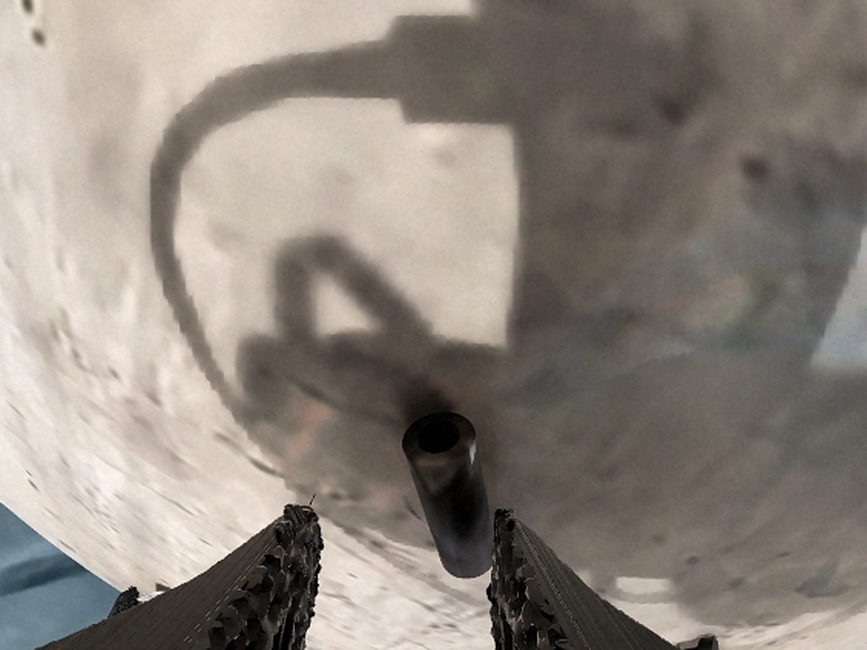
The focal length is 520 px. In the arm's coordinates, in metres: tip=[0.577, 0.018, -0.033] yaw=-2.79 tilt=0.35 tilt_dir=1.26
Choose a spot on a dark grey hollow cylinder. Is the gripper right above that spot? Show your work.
Dark grey hollow cylinder: pixel (441, 437)
Going straight down, the gripper lands at: (426, 469)
Offset right in the image: about 0.004 m
Offset up in the image: about 0.016 m
Image right, in the arm's axes = (cos(yaw), sin(yaw)) = (cos(-2.79), sin(-2.79)) = (-0.939, -0.344)
Image up, in the arm's axes = (-sin(yaw), cos(yaw)) = (0.344, -0.939)
Move = offset right * image right + offset up * image up = 0.004 * (-0.939, -0.344) + 0.016 * (0.344, -0.939) = (0.002, -0.016) m
Target = tip + move = (0.577, 0.018) + (0.002, -0.016) = (0.579, 0.002) m
Length of the move = sqrt(0.002^2 + (-0.016)^2) = 0.016 m
Lined up (within 0.02 m)? 0.016 < 0.02, so yes
